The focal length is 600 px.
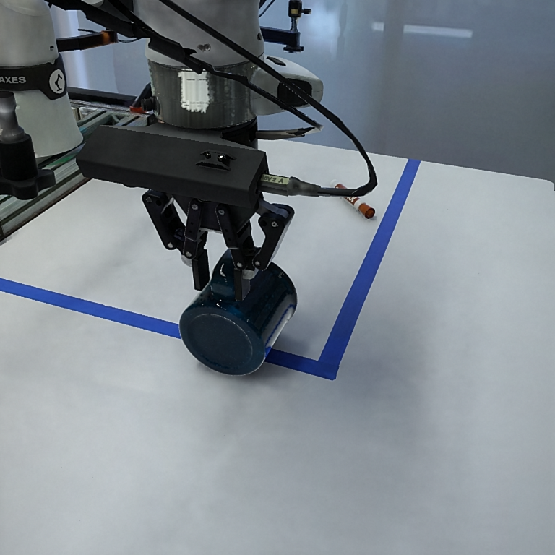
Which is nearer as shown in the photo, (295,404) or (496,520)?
(496,520)

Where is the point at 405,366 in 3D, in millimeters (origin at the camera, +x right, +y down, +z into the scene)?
(141, 98, 654)

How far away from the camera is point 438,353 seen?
67.3cm

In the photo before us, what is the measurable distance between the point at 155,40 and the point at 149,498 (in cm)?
36.7

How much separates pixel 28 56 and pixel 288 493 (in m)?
0.745

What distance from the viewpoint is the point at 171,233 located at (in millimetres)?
569

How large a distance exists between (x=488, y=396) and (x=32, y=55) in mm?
793

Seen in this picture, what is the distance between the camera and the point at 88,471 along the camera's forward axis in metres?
0.531

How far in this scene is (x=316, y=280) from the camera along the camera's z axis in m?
0.788

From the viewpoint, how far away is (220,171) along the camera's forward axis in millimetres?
395

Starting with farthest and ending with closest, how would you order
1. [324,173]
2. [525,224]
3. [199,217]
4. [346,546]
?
[324,173]
[525,224]
[199,217]
[346,546]

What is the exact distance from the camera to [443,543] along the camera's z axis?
482 millimetres

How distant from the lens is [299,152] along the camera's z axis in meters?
1.146

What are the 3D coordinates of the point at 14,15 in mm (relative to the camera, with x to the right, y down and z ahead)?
(-379, -376, 855)

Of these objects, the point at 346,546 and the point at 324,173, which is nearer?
the point at 346,546

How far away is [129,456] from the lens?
545mm

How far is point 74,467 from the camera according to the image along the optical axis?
533 millimetres

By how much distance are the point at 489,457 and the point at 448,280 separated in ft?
0.964

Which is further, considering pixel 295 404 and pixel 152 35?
pixel 295 404

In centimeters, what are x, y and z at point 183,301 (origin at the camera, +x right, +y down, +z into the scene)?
(-11.8, 3.0, 74.3)

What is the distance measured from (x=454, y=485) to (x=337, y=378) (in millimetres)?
162

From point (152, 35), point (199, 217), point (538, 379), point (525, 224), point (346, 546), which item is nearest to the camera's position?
point (152, 35)

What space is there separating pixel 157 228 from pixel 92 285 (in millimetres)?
260
